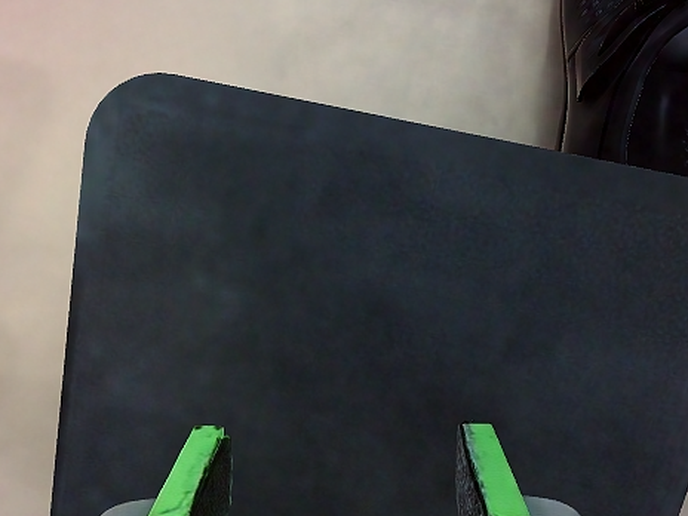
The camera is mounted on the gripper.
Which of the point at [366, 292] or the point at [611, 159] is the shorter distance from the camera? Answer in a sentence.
That would be the point at [366, 292].

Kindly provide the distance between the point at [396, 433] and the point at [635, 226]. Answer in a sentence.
The distance is about 101 millimetres.

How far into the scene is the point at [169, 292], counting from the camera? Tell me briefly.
Roughly 196 millimetres.

